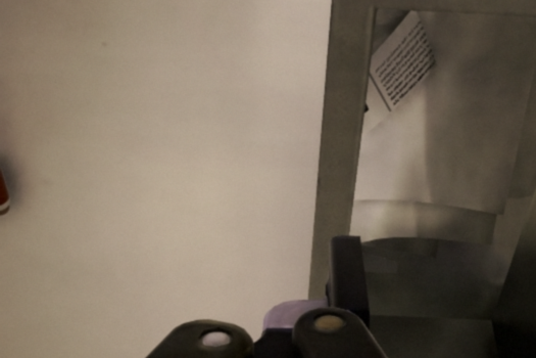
in-plane offset from the gripper's centerline to the point at (86, 319) - Left 16.7 cm, down 13.8 cm
end effector to the point at (418, 165) axial - 35.7 cm
the point at (86, 319) depth along approach from the gripper tips - 22.1 cm
